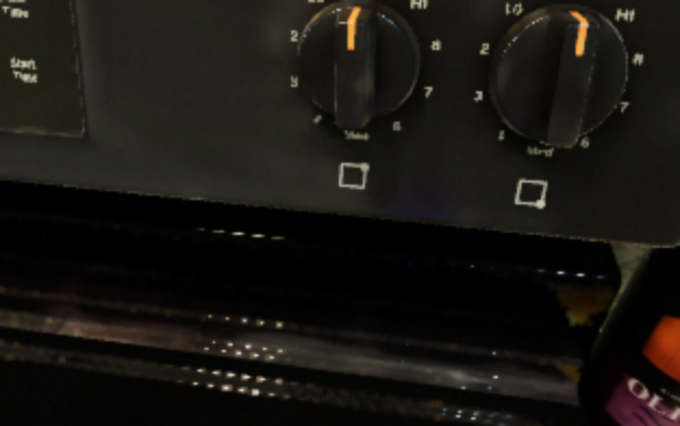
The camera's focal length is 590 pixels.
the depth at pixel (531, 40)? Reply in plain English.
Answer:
20.8 centimeters, roughly.
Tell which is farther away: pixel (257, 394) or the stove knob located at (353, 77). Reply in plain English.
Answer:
Pixel (257, 394) is more distant.
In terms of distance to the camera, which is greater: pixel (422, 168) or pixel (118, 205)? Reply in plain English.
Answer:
Pixel (118, 205) lies farther out.
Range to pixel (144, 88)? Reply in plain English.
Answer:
It's about 23.9 centimeters away.
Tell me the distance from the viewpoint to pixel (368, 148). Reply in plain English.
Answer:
Somewhere near 24.5 centimeters.
